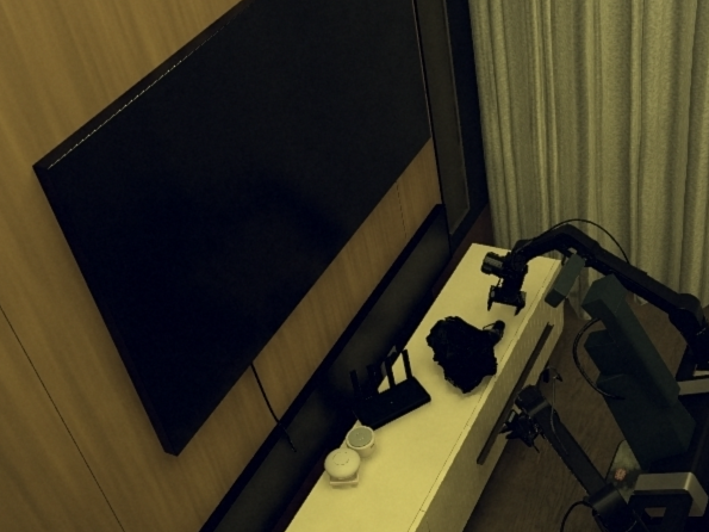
how far away is the small round speaker at 365,438 from the camera in this shot
In meters, please.
2.52 m
How far into the scene is the black wi-fi router at 400,406, counting from the camera in meters?
2.62 m
How much distance separates the camera from the white cabinet at 482,431 in meters?
2.64 m
Camera distance of the spot at 441,285 in meters?
3.17 m
What's the z-distance of the spot at 448,172 from the camera in meters?
3.02 m
Work out how far the spot at 322,311 is from the camera's viewpoint. In meters, please.
2.49 m
Which of the spot at 353,356 and the spot at 141,421 is at the front, depth-wise?
the spot at 141,421
